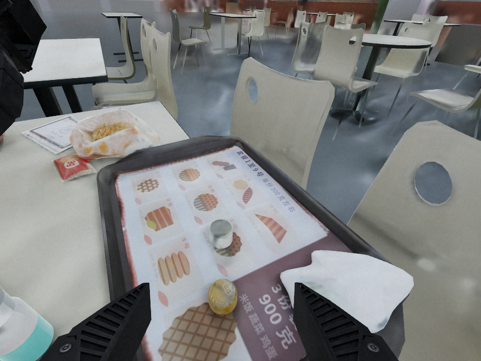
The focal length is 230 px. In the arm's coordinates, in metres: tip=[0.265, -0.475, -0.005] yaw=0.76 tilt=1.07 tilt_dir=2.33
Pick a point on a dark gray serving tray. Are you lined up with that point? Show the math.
Dark gray serving tray: at (199, 143)
Spot straight below the gripper: (223, 330)
Error right in the picture ≈ -0.055 m
Error up in the picture ≈ 0.340 m
Picture right, in the arm's axes = (cos(yaw), sin(yaw)) = (cos(0.76), sin(0.76)) = (0.725, 0.689)
Picture up, in the arm's axes = (-sin(yaw), cos(yaw)) = (-0.689, 0.725)
Move = error right × picture right + error up × picture up = -0.055 × (0.725, 0.689) + 0.340 × (-0.689, 0.725) = (-0.274, 0.209) m
Target = tip + move = (0.265, -0.475) + (-0.274, 0.209) = (-0.009, -0.266) m
Length of the move = √((-0.274)² + 0.209²) = 0.345 m
Lined up (within 0.02 m)? 0.345 ≥ 0.02, so no
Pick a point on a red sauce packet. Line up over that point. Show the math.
Red sauce packet: at (63, 166)
Spot straight below the gripper: (223, 330)
Error right in the picture ≈ -0.308 m
Error up in the picture ≈ 0.272 m
Picture right, in the arm's axes = (cos(yaw), sin(yaw)) = (cos(0.76), sin(0.76)) = (0.725, 0.689)
Picture up, in the arm's axes = (-sin(yaw), cos(yaw)) = (-0.689, 0.725)
Move = error right × picture right + error up × picture up = -0.308 × (0.725, 0.689) + 0.272 × (-0.689, 0.725) = (-0.411, -0.015) m
Target = tip + move = (0.265, -0.475) + (-0.411, -0.015) = (-0.146, -0.490) m
Length of the move = √((-0.411)² + (-0.015)²) = 0.411 m
Lined up before the move (within 0.02 m)? 0.411 ≥ 0.02, so no
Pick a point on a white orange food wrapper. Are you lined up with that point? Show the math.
White orange food wrapper: at (142, 139)
Spot straight below the gripper: (223, 330)
Error right in the picture ≈ -0.165 m
Error up in the picture ≈ 0.318 m
Picture right, in the arm's axes = (cos(yaw), sin(yaw)) = (cos(0.76), sin(0.76)) = (0.725, 0.689)
Picture up, in the arm's axes = (-sin(yaw), cos(yaw)) = (-0.689, 0.725)
Move = error right × picture right + error up × picture up = -0.165 × (0.725, 0.689) + 0.318 × (-0.689, 0.725) = (-0.339, 0.117) m
Target = tip + move = (0.265, -0.475) + (-0.339, 0.117) = (-0.074, -0.358) m
Length of the move = √((-0.339)² + 0.117²) = 0.359 m
Lined up (within 0.02 m)? 0.359 ≥ 0.02, so no
